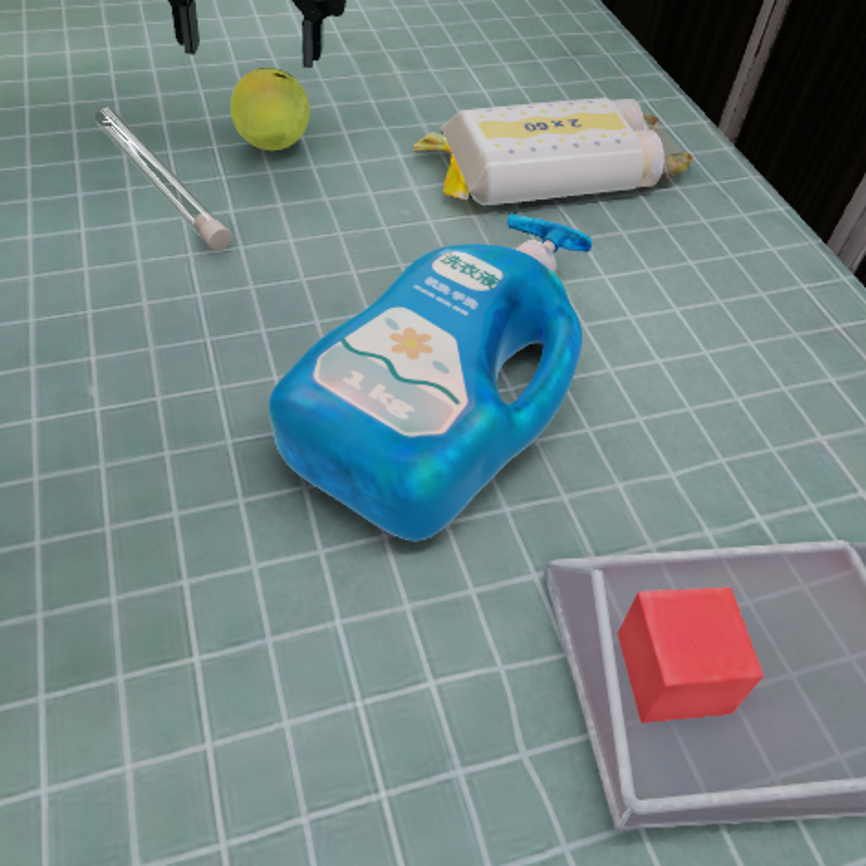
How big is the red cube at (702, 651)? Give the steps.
Actual span ≈ 6.6 cm
Edges: (624, 659), (752, 646)
Apparent span = sqrt((752 - 624)^2 + (659 - 646)^2) = 129 px
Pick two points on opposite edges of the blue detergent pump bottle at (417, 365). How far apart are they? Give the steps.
Actual span ≈ 12.7 cm
Edges: (364, 311), (510, 460)
Apparent span = sqrt((510 - 364)^2 + (460 - 311)^2) = 209 px
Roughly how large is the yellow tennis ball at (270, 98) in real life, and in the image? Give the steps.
Actual span ≈ 6.5 cm
Edges: (270, 68), (270, 149)
Apparent span = 149 - 68 = 81 px
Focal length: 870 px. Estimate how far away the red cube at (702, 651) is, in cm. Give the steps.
Distance = focal length * actual span / apparent span = 870 * 6.6 / 129 = 44.5 cm
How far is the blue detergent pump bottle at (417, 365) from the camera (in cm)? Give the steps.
Distance = focal length * actual span / apparent span = 870 * 12.7 / 209 = 52.9 cm
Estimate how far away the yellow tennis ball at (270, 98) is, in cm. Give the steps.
Distance = focal length * actual span / apparent span = 870 * 6.5 / 81 = 69.8 cm
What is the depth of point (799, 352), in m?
0.638
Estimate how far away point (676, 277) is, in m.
0.684
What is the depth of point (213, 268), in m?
0.655
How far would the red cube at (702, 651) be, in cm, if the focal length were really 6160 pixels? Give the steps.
Distance = focal length * actual span / apparent span = 6160 * 6.6 / 129 = 315.2 cm
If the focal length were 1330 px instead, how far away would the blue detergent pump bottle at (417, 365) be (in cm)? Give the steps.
Distance = focal length * actual span / apparent span = 1330 * 12.7 / 209 = 80.8 cm
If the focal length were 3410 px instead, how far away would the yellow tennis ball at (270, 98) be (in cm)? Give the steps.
Distance = focal length * actual span / apparent span = 3410 * 6.5 / 81 = 273.6 cm
